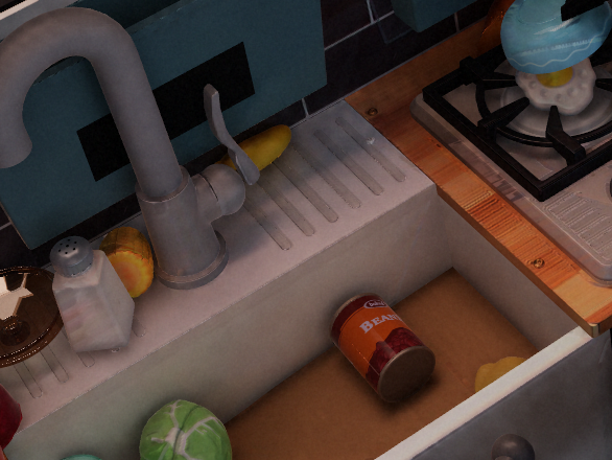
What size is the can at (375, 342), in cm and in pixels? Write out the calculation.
Physical size ~ 7.4 cm
Opposite edges: (341, 306), (420, 388)
Size in the image = sqrt((420 - 341)**2 + (388 - 306)**2) = 114 px
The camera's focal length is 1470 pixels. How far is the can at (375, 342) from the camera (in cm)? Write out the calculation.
Distance = focal length * physical size / size in the image = 1470 * 7.4 / 114 = 95.4 cm
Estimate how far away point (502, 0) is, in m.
1.046
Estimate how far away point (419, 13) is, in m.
0.993
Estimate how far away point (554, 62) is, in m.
0.929
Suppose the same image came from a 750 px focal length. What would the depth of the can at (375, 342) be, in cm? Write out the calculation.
Distance = focal length * physical size / size in the image = 750 * 7.4 / 114 = 48.7 cm
